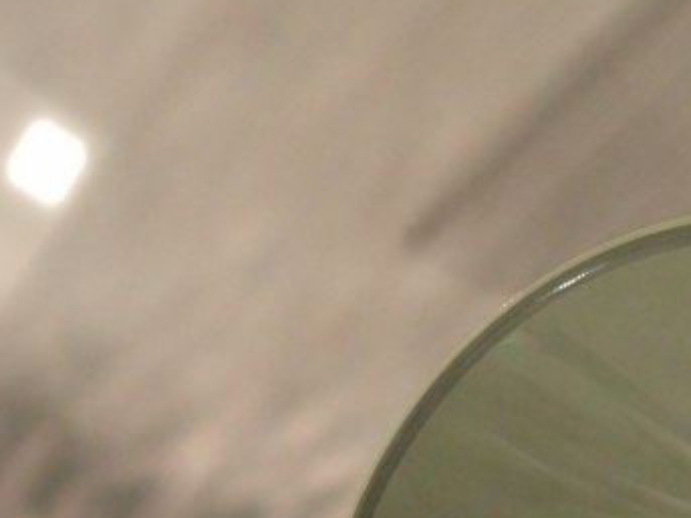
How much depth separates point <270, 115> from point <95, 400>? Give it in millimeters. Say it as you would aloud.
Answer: seventy-eight millimetres
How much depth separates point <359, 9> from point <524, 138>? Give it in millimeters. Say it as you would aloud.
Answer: forty-six millimetres
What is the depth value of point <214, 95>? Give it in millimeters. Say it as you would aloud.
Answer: three hundred one millimetres
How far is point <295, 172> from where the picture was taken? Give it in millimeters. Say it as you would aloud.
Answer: three hundred twenty-eight millimetres
